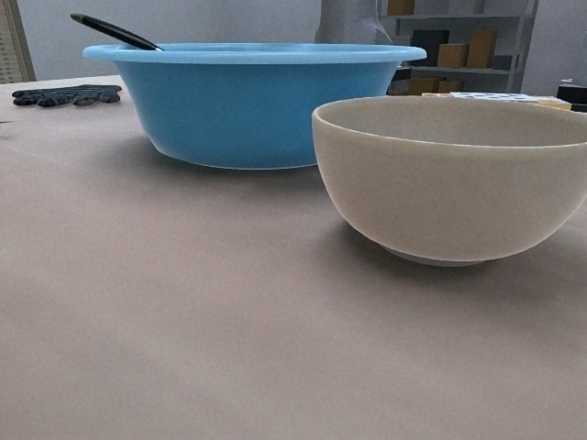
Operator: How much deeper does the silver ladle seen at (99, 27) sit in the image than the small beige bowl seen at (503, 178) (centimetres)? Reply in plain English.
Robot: That's about 23.7 cm.
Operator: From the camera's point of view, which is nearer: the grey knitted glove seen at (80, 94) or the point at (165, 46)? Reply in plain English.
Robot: The point at (165, 46) is nearer.
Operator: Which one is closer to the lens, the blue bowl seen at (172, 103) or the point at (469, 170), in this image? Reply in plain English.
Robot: Pretty sure it's the point at (469, 170).
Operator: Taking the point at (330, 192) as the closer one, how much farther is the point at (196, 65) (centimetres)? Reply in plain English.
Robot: The point at (196, 65) is farther by 6.9 cm.
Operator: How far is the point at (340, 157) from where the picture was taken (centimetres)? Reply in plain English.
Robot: About 15.9 cm from the camera.
